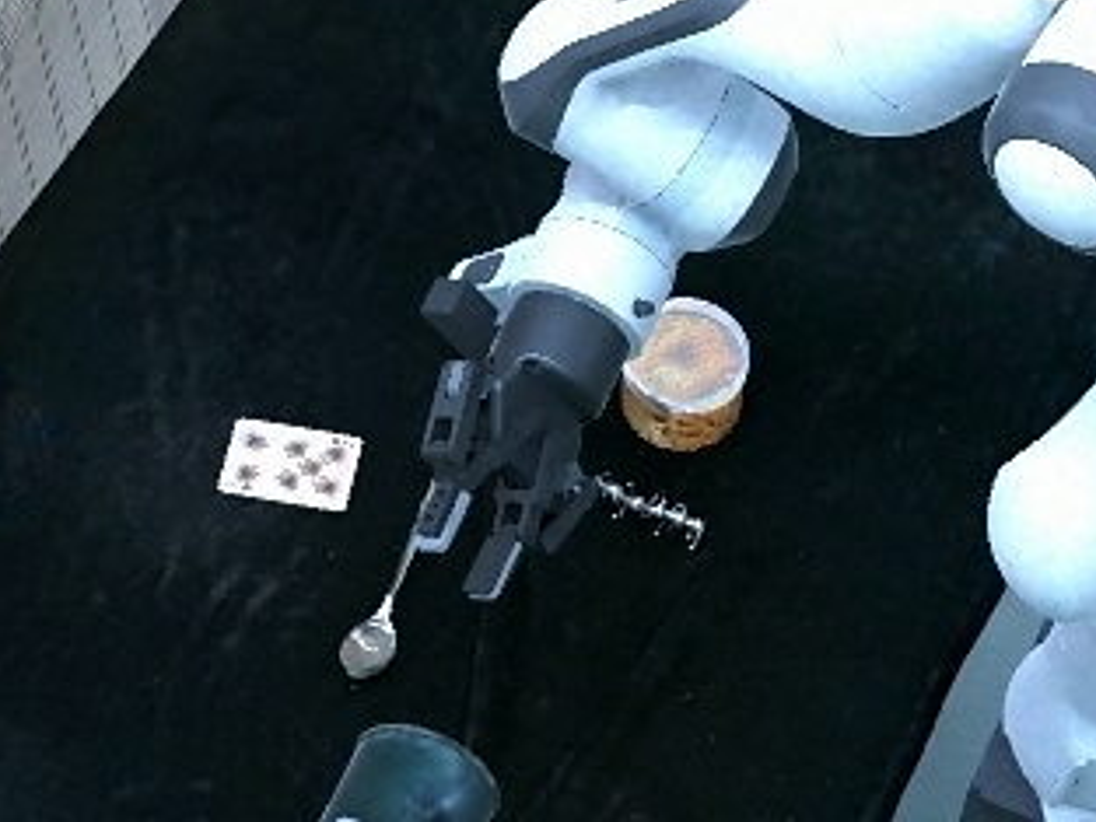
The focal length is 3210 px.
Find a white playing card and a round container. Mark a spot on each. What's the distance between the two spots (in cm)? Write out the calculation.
White playing card: at (302, 466), depth: about 215.6 cm
Round container: at (642, 414), depth: about 216.4 cm
Offset across the image: about 23.0 cm
Depth offset = 216.4 - 215.6 = 0.8 cm
Total distance = sqrt(offset across the image^2 + depth offset^2) = sqrt(23.0^2 + 0.8^2) = 23.0 cm
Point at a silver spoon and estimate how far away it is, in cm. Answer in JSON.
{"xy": [365, 638], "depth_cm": 208.8}
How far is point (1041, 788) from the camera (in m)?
2.03
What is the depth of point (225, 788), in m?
2.02
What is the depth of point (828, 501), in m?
2.17
